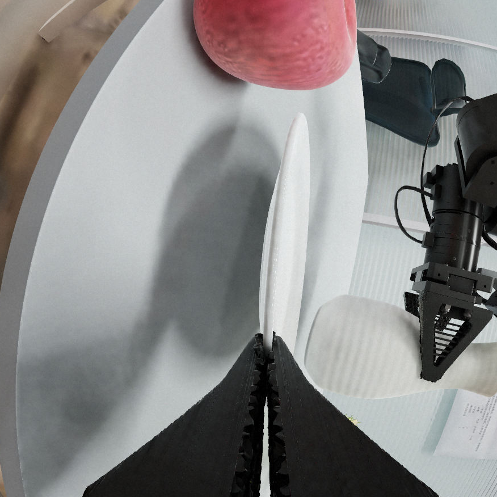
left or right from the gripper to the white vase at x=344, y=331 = right
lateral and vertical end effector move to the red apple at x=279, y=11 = right by 0.4 cm, up by 11.0 cm
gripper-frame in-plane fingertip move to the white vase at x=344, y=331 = right by 6.4 cm, down by 8.8 cm
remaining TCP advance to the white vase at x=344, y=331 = 10.9 cm
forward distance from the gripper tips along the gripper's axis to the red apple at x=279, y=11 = 1.6 cm
